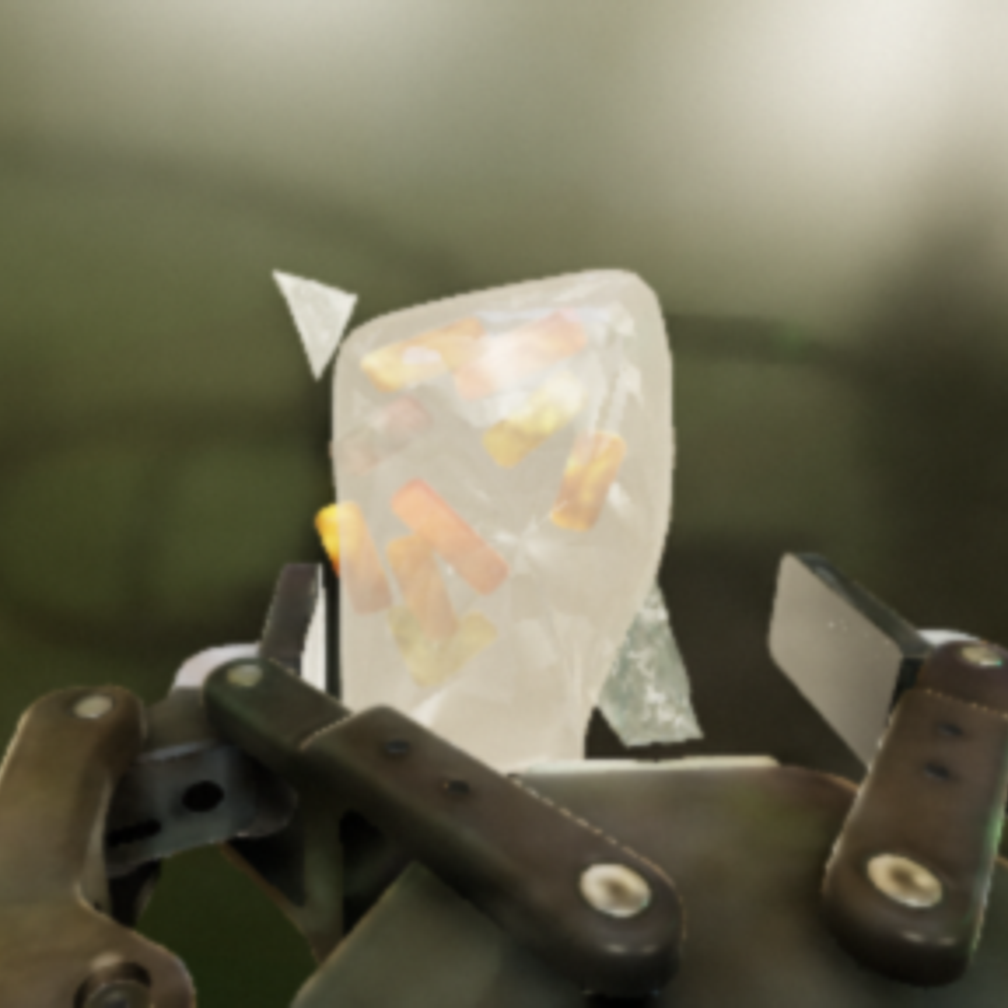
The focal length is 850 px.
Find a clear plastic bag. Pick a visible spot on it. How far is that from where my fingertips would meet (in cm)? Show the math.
Where the fingertips would meet: pixel (536, 574), depth ≈ 17.4 cm
Clear plastic bag: pixel (512, 523), depth ≈ 19.8 cm
Ahead = object depth - fingertip depth = 19.8 - 17.4 = 2.4 cm
Right of the fingertips ≈ -0.2 cm
Down from the fingertips ≈ -1.0 cm
Distance = √(ahead² + right² + down²) = √(2.4² + (-0.2)² + (-1.0)²) = 2.6 cm
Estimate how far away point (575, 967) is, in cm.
6.9
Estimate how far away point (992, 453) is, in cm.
23.0
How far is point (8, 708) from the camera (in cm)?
24.0
